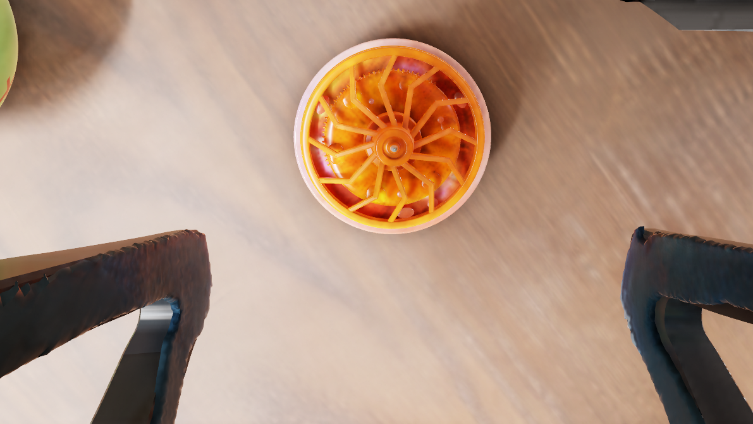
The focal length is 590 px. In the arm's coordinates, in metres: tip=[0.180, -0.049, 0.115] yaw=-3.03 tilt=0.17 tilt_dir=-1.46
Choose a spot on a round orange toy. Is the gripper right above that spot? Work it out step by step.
Round orange toy: pixel (361, 135)
Spot straight below the gripper: (402, 198)
Gap right in the image: about -0.010 m
Gap up in the image: about 0.015 m
Image right, in the arm's axes = (cos(yaw), sin(yaw)) = (cos(-3.03), sin(-3.03)) = (-0.994, -0.111)
Image up, in the arm's axes = (-sin(yaw), cos(yaw)) = (0.111, -0.994)
Move = gap right * image right + gap up * image up = -0.010 * (-0.994, -0.111) + 0.015 * (0.111, -0.994) = (0.012, -0.014) m
Target = tip + move = (0.180, -0.049) + (0.012, -0.014) = (0.192, -0.063) m
Length of the move = sqrt(0.012^2 + (-0.014)^2) = 0.018 m
Lined up (within 0.02 m)? 0.018 < 0.02, so yes
